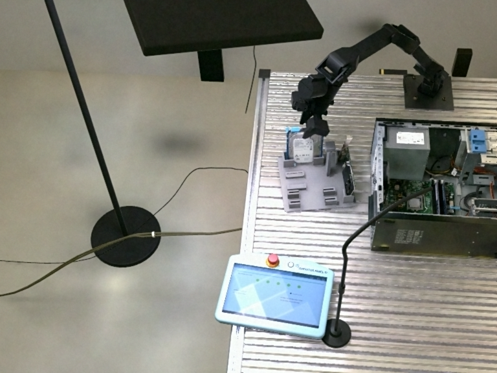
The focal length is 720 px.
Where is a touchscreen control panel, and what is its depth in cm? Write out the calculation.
Pixel: (298, 312)
Edge pixels: (222, 284), (329, 303)
Span in the image = √((329 - 222)² + (303 - 284)²) = 109 px
Actual span ≈ 29.9 cm
Depth = focal length · actual span / span in the image = 720 · 29.9 / 109 = 197.5 cm
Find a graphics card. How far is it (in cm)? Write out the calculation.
Pixel: (343, 153)
Edge pixels: (344, 141), (347, 195)
Span in the image = √((347 - 344)² + (195 - 141)²) = 54 px
Actual span ≈ 16.8 cm
Depth = focal length · actual span / span in the image = 720 · 16.8 / 54 = 224.0 cm
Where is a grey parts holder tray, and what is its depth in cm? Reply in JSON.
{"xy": [322, 181], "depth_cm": 223.1}
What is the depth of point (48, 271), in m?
3.011
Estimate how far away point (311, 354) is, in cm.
191.0
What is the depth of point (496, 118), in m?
2.377
